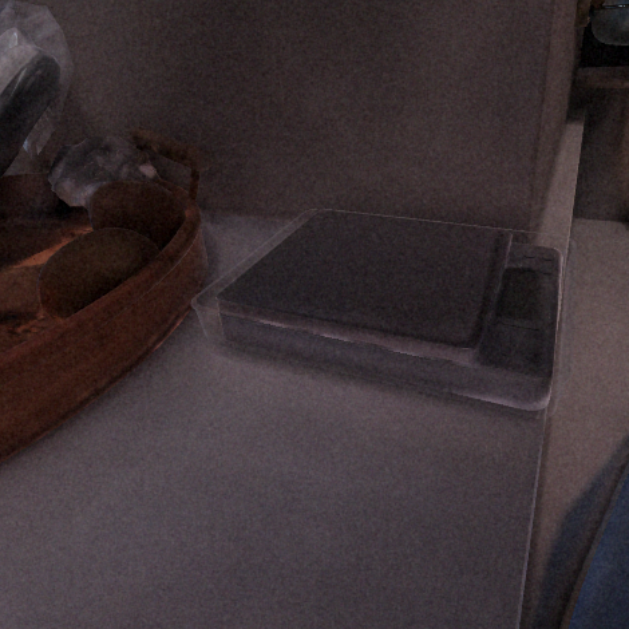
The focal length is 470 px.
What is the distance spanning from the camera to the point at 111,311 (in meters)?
0.172

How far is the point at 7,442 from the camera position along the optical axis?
158 mm

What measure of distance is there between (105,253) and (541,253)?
187 millimetres

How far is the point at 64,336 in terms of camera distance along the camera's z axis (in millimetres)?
159

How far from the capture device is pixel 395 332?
0.524ft

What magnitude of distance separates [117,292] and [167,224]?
5.7cm

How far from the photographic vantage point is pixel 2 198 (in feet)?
1.128

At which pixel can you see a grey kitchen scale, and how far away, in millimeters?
(308, 311), 175 millimeters

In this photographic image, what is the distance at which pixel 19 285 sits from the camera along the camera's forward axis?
10.02 inches

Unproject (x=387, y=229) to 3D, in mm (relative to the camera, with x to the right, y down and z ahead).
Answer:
(38, -50, 230)

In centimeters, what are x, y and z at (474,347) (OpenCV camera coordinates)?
(5.2, 0.6, 15.0)

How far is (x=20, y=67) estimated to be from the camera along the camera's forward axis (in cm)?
23.7

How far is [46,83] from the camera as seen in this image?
0.779 feet
